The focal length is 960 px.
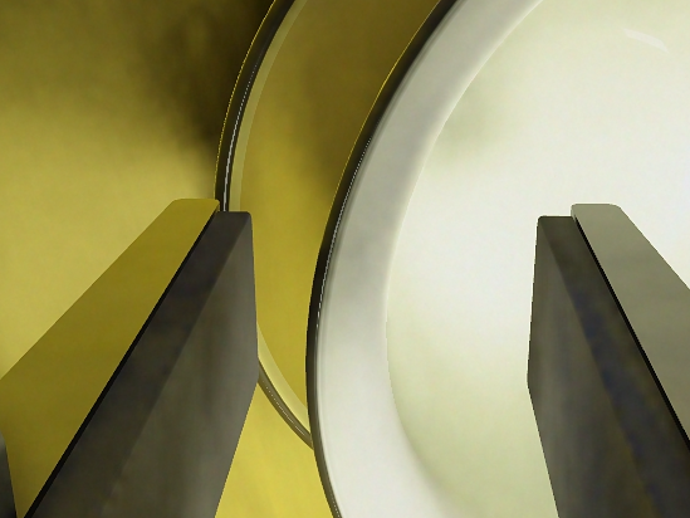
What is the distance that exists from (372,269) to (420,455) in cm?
3.1

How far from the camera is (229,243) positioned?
3.13 inches

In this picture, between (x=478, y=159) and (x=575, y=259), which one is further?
(x=478, y=159)

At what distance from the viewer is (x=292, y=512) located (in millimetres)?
153

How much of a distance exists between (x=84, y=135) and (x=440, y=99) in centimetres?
6.6

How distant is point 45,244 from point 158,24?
0.108 ft

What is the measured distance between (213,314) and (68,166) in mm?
63

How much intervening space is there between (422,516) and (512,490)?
2.9 cm

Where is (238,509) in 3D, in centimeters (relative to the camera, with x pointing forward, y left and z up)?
(15.1, 1.7, -3.9)

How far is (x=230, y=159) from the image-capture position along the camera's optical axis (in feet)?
0.352

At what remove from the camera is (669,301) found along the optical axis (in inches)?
2.60

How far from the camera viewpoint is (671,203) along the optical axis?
135 mm

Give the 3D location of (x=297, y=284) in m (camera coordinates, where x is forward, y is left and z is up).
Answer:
(0.124, 0.006, -0.003)

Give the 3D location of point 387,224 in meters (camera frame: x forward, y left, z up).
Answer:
(0.076, -0.003, 0.003)

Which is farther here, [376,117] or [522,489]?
[522,489]

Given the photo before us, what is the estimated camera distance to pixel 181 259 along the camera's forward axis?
74 millimetres

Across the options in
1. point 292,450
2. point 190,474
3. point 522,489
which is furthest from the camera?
point 292,450

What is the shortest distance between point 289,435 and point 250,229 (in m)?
0.068

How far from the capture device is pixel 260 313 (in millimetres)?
118

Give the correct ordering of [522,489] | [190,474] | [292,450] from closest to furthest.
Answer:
1. [190,474]
2. [522,489]
3. [292,450]

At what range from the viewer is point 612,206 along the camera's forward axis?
86 mm

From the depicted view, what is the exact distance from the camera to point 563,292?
71 mm
